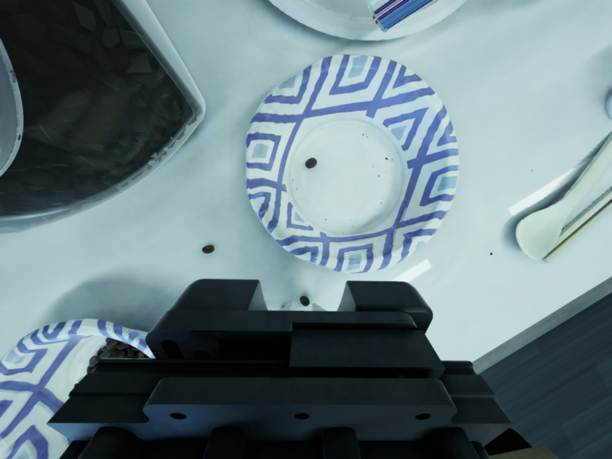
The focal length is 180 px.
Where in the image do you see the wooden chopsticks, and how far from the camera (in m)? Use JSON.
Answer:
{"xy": [606, 207], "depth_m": 0.167}

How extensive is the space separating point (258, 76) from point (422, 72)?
0.467 ft

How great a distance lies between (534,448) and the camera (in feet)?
1.063

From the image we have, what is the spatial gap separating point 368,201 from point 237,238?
121 mm

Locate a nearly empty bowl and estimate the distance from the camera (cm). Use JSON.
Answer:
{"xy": [383, 219], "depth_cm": 15.8}

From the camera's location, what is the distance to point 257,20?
0.152 m

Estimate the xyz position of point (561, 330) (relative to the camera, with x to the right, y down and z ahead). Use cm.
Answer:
(155.1, 61.4, 110.4)

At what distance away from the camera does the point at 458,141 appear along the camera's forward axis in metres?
0.162

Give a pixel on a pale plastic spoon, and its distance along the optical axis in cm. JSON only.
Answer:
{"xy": [530, 232], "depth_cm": 16.7}

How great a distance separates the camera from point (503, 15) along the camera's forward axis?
15.7cm

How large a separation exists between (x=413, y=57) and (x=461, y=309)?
23.1cm

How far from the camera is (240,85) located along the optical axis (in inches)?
6.08

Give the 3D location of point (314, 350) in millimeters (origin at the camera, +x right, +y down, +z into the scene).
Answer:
(2, 24, 36)

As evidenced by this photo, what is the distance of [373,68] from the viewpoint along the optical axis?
0.401 ft

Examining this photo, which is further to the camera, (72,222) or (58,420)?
(72,222)

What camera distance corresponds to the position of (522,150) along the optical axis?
0.540 feet

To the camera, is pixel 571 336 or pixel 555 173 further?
pixel 571 336

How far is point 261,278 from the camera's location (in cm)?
16.4

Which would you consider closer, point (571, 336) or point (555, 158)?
point (555, 158)

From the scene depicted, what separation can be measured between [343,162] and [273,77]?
93 millimetres
